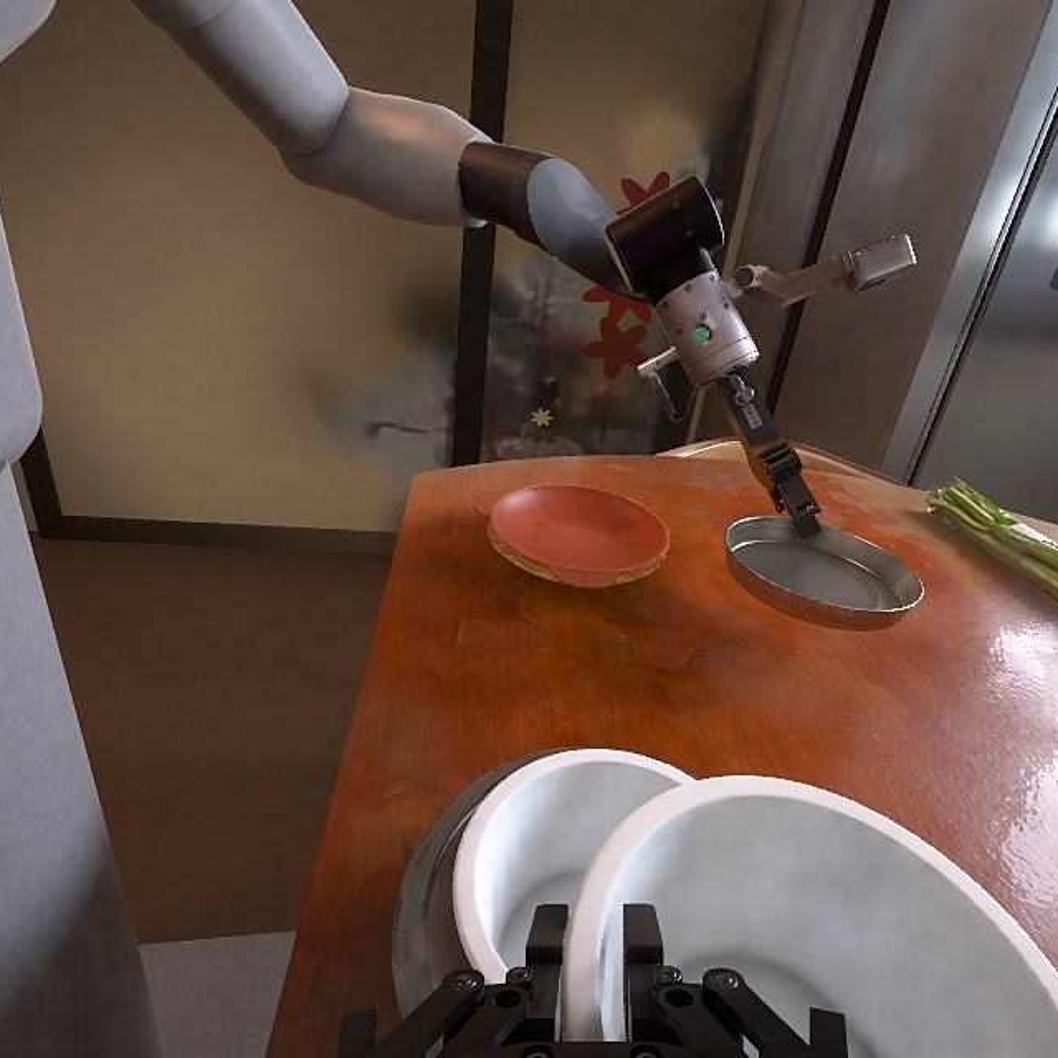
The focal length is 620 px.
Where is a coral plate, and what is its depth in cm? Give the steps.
Location: (531, 516)
Edge pixels: (487, 536), (669, 536)
Size in pixels = 669 − 487 = 182 px
True size ≈ 15.8 cm
Depth = focal length × true size ÷ size in pixels = 620 × 15.8 ÷ 182 = 53.8 cm
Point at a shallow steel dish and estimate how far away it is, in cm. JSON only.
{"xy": [766, 551], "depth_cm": 49.1}
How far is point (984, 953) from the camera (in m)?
0.15
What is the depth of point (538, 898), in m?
0.26
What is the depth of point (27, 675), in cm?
25.8
